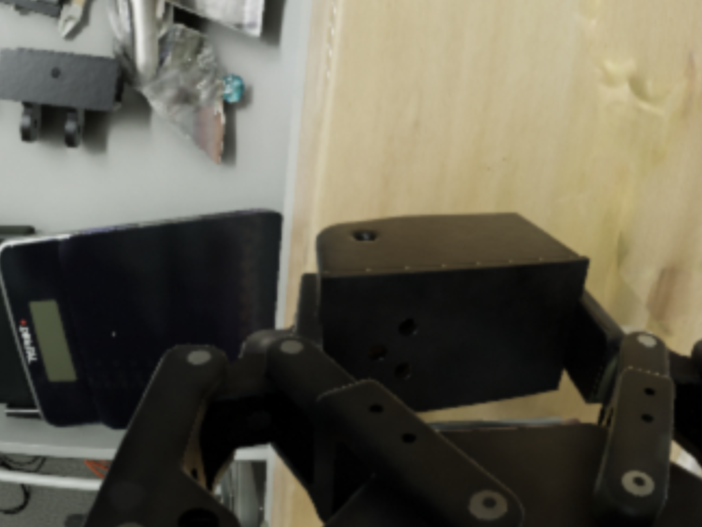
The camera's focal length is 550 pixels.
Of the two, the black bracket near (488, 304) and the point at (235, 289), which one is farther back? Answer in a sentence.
Between the black bracket near (488, 304) and the point at (235, 289), the one lying at greater depth is the point at (235, 289).
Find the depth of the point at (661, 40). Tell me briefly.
The point at (661, 40) sits 237mm from the camera.
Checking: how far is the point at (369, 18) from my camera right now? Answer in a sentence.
From the look of it, the point at (369, 18) is 200mm from the camera.
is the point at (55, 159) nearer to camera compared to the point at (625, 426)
no
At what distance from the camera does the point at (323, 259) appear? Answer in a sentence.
The camera's distance to the point at (323, 259) comes out to 136mm.
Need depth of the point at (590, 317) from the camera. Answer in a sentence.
In camera coordinates, the point at (590, 317) has a depth of 139mm.
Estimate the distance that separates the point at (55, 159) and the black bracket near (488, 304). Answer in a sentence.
Measured in 3D, the distance from the point at (55, 159) to the black bracket near (488, 304) is 302mm.
